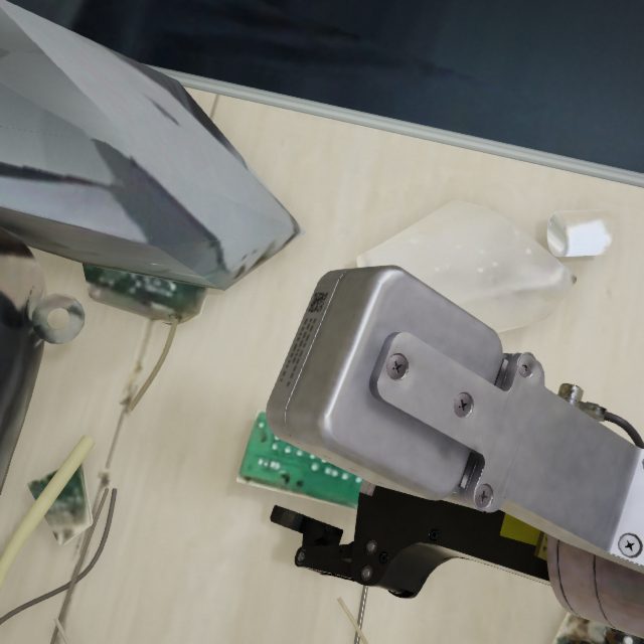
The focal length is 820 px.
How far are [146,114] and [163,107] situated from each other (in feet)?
0.076

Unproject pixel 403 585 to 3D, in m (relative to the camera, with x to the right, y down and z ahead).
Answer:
(0.032, 0.105, 0.327)

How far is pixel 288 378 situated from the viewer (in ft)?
0.582

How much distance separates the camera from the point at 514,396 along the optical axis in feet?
0.611

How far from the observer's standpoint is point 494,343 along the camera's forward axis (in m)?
0.187

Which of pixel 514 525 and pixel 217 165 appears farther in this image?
pixel 217 165

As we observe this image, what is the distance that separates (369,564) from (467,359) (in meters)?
0.168

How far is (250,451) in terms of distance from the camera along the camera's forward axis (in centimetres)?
40.1

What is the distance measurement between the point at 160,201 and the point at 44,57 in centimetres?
10.7

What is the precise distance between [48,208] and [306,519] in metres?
0.173

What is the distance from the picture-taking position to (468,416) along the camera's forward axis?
0.179 m

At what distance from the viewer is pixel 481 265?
16.27 inches

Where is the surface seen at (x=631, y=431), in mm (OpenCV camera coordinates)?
(113, 40, 300)

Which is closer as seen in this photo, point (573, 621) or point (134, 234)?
point (134, 234)

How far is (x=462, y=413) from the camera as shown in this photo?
7.00 inches

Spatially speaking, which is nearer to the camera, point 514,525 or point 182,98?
point 514,525

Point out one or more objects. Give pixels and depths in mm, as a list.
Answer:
- pale yellow cable [77, 455]: 395 mm

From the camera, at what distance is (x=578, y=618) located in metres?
0.385
